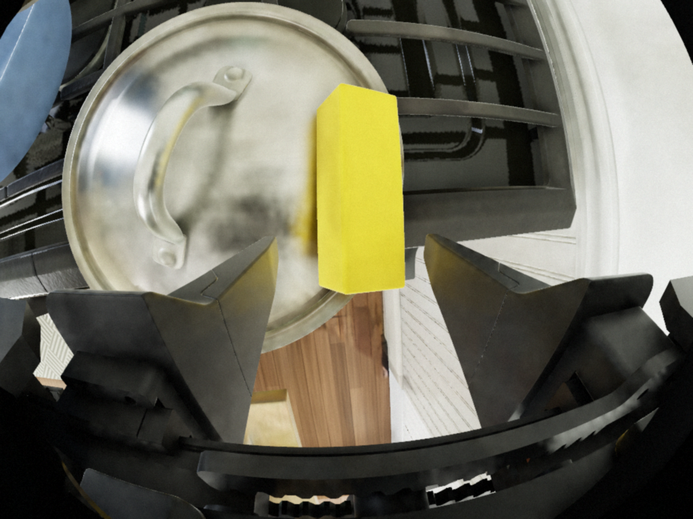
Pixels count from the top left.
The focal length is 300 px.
Work out how far the spot at pixel column 197, row 203 is from the camera's viewpoint.
Around 121 millimetres.

Would you say the stove grate at column 431, row 217 lies more than 280 millimetres from where the camera is?
No.

Looking at this photo, what's the depth of the yellow block at column 348, row 237?
Around 106 millimetres.

Which one is more in the foreground, the spot at pixel column 217, row 236 or the spot at pixel column 406, row 132?
The spot at pixel column 217, row 236.

How far apart, point to point, are the yellow block at column 348, row 237 and the spot at pixel column 145, row 57?
Around 157 millimetres.

From where this photo was taken, how far away is the spot at pixel column 187, row 279?
Around 131 millimetres.

Tell me the distance from the viewpoint to the spot at pixel column 459, row 211.
Around 155 millimetres.

